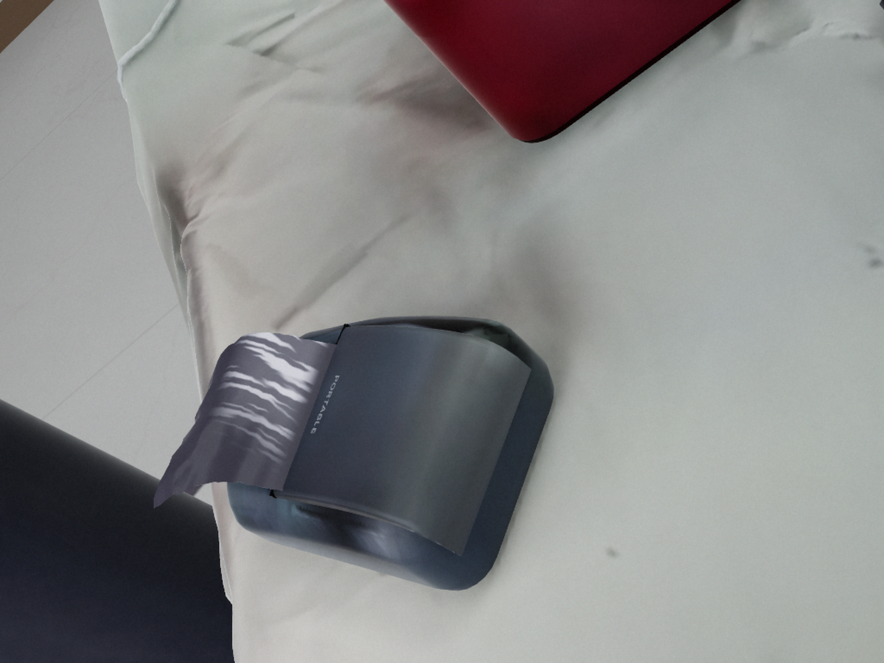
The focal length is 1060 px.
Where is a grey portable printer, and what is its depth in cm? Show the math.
Pixel: (361, 418)
Opposite edges: (209, 381), (527, 472)
Apparent size = √((527 − 209)² + (472 − 381)²) = 331 px
Real size ≈ 12.5 cm
Distance from the camera = focal length × real size / apparent size = 1060 × 12.5 / 331 = 40.0 cm
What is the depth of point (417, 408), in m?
0.362
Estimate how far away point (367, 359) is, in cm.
38.8
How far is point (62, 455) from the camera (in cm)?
62.7
